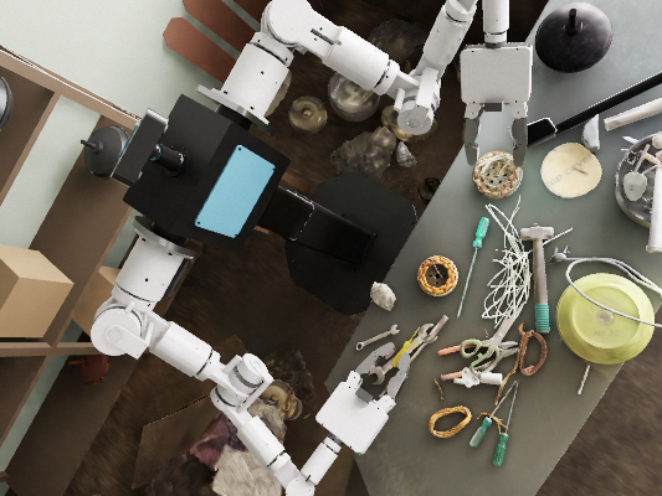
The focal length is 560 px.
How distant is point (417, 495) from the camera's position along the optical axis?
4.870 feet

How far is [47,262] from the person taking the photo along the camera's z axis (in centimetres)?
233.6

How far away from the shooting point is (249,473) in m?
2.319

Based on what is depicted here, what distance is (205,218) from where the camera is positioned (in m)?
1.305

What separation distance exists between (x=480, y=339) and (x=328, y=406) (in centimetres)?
44.4

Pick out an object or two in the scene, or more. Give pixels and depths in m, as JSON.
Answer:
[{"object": "black rounded vessel", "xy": [568, 47], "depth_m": 1.420}, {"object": "round beige disc", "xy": [570, 166], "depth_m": 1.456}, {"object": "black mallet", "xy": [543, 125], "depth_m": 1.457}]

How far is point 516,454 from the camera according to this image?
140.3cm

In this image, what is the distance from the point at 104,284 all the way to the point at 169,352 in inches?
51.48

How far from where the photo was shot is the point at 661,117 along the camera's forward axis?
1.389 m

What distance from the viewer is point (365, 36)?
2.647m

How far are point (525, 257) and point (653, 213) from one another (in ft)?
1.036

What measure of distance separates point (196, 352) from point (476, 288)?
0.765 meters

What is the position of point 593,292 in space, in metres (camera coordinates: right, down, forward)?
(0.625, 0.105, 1.301)

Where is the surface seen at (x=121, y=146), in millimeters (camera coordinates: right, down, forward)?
(-813, -393, 2199)

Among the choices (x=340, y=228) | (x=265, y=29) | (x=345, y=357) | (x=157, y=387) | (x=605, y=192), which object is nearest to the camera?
(x=265, y=29)

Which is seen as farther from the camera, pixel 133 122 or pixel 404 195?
pixel 404 195

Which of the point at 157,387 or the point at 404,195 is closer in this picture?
the point at 404,195

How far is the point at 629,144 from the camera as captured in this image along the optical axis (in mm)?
1410
